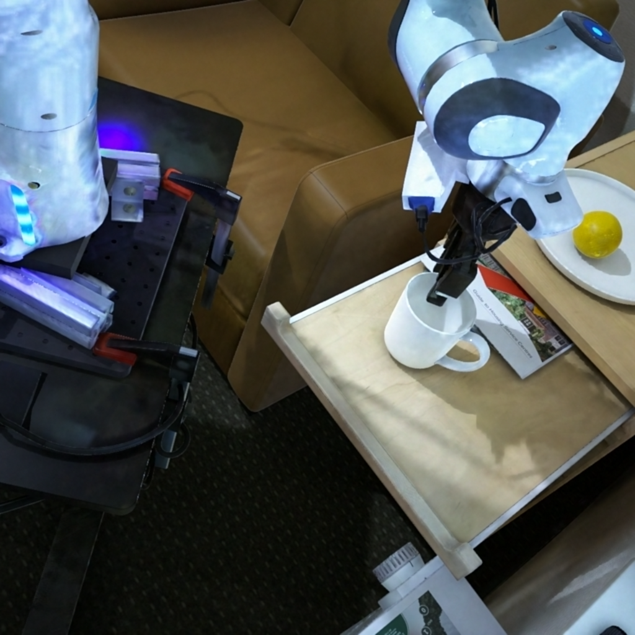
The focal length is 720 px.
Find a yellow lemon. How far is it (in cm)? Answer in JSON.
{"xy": [595, 230], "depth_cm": 103.0}
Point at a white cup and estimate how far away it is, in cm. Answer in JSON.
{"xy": [415, 328], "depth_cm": 84.9}
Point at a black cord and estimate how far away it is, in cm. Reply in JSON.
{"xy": [120, 447], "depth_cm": 69.8}
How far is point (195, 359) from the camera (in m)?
0.740
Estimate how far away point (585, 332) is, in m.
0.995
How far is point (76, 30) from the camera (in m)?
0.564
